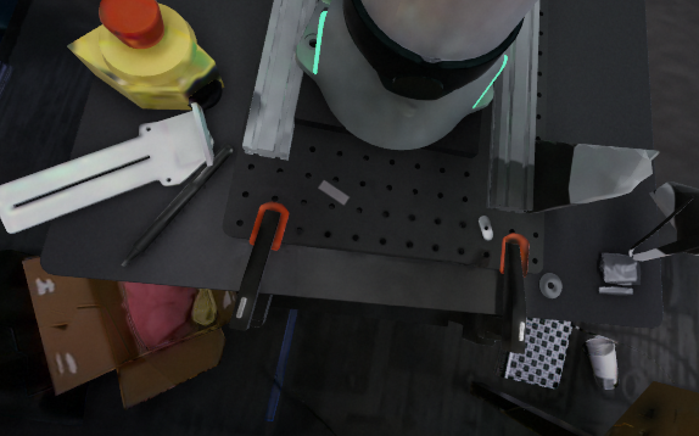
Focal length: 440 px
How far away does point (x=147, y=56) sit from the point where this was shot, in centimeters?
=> roughly 35.4 centimeters
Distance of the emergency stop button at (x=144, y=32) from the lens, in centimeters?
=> roughly 33.0 centimeters
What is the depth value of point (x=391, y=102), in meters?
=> roughly 0.323 meters
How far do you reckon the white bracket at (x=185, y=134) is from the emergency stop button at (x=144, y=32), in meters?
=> roughly 0.102 meters
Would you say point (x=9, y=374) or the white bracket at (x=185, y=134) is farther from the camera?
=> point (x=9, y=374)
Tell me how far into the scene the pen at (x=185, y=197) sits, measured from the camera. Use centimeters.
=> roughly 40.1 centimeters
